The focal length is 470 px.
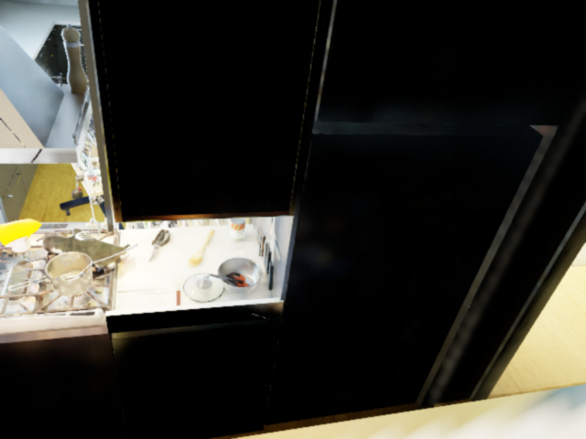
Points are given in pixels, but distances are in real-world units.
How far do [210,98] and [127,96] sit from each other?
8.89 inches

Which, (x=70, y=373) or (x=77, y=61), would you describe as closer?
(x=77, y=61)

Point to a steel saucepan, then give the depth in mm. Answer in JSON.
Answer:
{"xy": [71, 261], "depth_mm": 1979}

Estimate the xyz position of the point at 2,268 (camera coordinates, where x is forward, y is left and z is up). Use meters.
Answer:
(2.072, 1.272, -0.214)

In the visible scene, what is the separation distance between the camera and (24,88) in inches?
53.21

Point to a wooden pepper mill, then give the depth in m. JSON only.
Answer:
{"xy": [74, 69], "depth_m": 1.606}

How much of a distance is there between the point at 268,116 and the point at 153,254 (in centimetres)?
106.8

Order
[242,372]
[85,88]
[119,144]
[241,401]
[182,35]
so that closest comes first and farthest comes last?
[182,35] < [119,144] < [85,88] < [242,372] < [241,401]

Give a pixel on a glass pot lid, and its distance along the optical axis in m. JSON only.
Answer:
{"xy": [201, 286], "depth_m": 2.035}

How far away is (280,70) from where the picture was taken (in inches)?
53.79

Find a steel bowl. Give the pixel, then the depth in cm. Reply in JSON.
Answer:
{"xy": [251, 273], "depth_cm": 217.9}

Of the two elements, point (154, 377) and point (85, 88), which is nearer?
point (85, 88)

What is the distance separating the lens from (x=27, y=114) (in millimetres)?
1308

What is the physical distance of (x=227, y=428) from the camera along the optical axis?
2.450 meters

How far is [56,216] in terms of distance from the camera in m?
3.760

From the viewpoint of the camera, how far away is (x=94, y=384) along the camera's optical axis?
2041mm

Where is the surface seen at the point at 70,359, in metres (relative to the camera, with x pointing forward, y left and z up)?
(1.915, 0.902, -0.568)

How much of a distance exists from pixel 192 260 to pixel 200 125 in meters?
0.954

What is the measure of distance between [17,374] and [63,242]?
1.834 ft

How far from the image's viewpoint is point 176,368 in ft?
6.768

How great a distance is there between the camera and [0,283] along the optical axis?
6.576 ft
